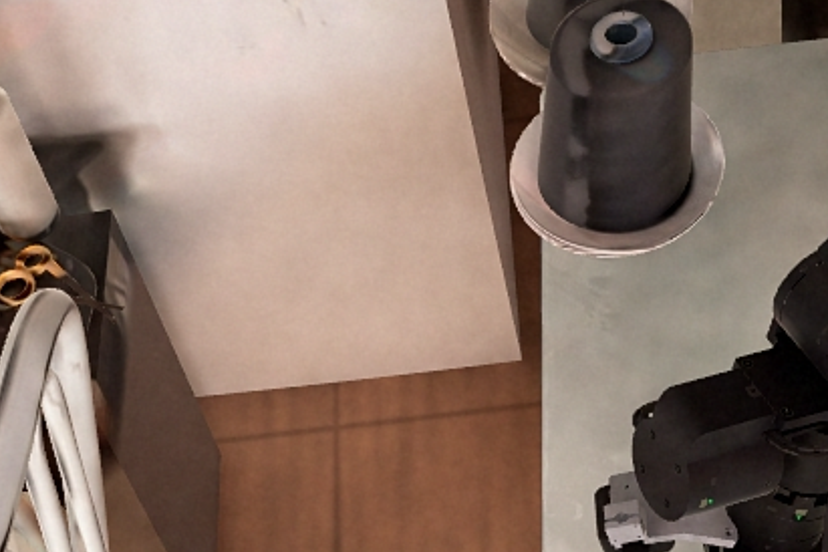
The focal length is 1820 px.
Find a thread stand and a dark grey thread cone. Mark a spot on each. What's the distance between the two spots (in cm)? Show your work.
Thread stand: at (546, 222), depth ≈ 111.8 cm
Dark grey thread cone: at (605, 99), depth ≈ 99.6 cm
Offset across the image ≈ 5.0 cm
Depth offset = 111.8 - 99.6 = 12.2 cm
Total distance = √(offset across the image² + depth offset²) = √(5.0² + 12.2²) = 13.2 cm
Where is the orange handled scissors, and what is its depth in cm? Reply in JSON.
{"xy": [43, 266], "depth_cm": 184.9}
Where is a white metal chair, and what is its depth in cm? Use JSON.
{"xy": [19, 389], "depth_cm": 118.1}
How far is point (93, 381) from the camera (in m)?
1.84
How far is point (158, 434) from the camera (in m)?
2.05
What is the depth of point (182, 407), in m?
2.17
